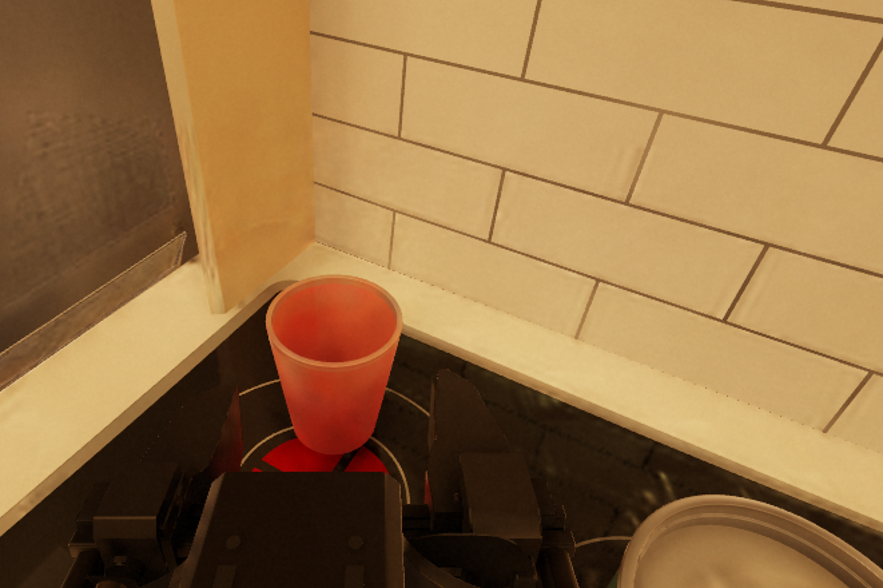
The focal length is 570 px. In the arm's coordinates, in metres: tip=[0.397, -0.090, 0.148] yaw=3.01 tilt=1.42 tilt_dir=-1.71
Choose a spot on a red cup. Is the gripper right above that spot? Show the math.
Red cup: at (326, 393)
Where the gripper would land: (336, 504)
Error right in the image ≈ -0.004 m
Error up in the image ≈ 0.013 m
Image right, in the arm's axes = (cos(yaw), sin(yaw)) = (cos(3.01), sin(3.01)) = (-0.991, 0.131)
Image up, in the arm's axes = (-sin(yaw), cos(yaw)) = (-0.131, -0.991)
Move = error right · image right + error up · image up = -0.004 · (-0.991, 0.131) + 0.013 · (-0.131, -0.991) = (0.002, -0.013) m
Goal = tip + move = (0.397, -0.090) + (0.002, -0.013) = (0.399, -0.103) m
Length of the move = √(0.002² + (-0.013)²) = 0.013 m
Lined up (within 0.02 m)? 0.013 < 0.02, so yes
